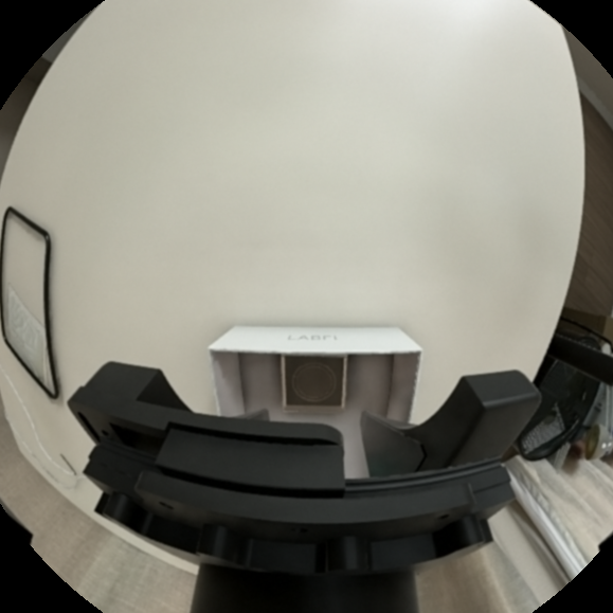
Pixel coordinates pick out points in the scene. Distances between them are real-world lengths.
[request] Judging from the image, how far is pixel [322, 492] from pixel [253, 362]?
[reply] roughly 154 mm
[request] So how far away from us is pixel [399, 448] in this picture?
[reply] roughly 78 mm
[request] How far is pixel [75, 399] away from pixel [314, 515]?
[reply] roughly 52 mm
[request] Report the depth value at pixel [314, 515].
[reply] roughly 24 mm
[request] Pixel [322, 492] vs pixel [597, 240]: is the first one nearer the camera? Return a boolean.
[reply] true
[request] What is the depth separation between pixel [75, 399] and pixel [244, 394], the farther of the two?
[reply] roughly 146 mm
